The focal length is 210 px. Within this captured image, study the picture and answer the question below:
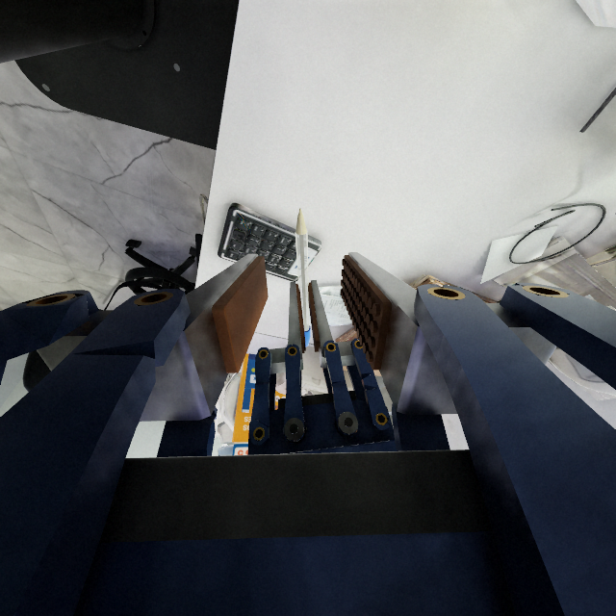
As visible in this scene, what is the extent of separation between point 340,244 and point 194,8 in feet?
1.859

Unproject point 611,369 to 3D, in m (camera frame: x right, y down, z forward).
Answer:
(0.035, 0.007, 0.024)

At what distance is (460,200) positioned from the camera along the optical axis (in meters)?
0.282

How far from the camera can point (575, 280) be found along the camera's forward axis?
0.346m

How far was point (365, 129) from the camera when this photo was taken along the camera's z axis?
0.216m

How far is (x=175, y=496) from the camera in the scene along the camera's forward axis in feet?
0.053

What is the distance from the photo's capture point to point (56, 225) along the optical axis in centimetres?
119.7

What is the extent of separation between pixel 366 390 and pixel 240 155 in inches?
10.37

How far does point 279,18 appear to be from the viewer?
0.522 ft

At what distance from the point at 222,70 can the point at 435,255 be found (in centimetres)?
62.7

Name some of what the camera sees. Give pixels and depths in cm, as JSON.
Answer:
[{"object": "office chair", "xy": [164, 275], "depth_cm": 119.9}, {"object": "pen", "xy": [300, 243], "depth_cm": 13.5}, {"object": "loose white slip", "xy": [494, 267], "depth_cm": 37.2}]

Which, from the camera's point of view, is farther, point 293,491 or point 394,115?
point 394,115

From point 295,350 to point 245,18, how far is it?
0.816 ft

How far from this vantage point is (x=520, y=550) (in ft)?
0.037

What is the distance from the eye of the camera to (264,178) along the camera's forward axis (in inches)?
9.89

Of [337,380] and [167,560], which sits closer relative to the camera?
[167,560]

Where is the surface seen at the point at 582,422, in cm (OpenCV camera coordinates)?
(2.1, 0.9, 1.6)

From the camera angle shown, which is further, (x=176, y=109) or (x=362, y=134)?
(x=176, y=109)
